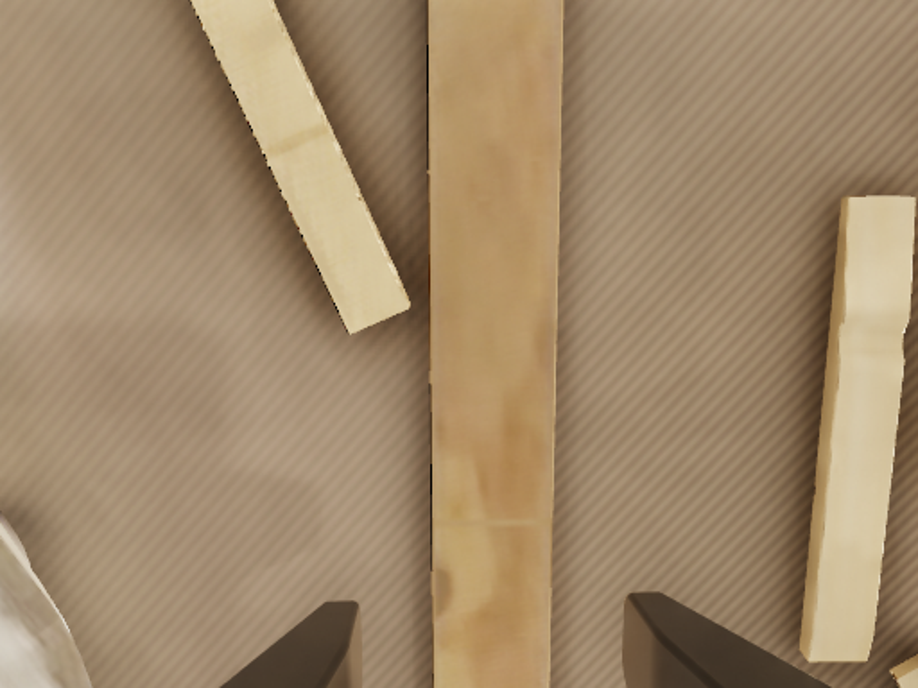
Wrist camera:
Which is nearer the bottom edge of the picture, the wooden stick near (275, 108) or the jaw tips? the jaw tips
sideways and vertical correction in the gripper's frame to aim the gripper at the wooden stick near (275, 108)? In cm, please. 2.8 cm left, 6.2 cm up
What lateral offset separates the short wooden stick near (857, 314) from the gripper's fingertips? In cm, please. 5.6 cm right
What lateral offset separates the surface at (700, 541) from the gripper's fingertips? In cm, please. 3.6 cm right
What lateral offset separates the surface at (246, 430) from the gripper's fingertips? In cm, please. 3.5 cm left
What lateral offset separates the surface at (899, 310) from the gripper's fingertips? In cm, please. 6.2 cm right
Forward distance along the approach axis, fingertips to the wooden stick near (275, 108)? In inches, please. about 1.3 in
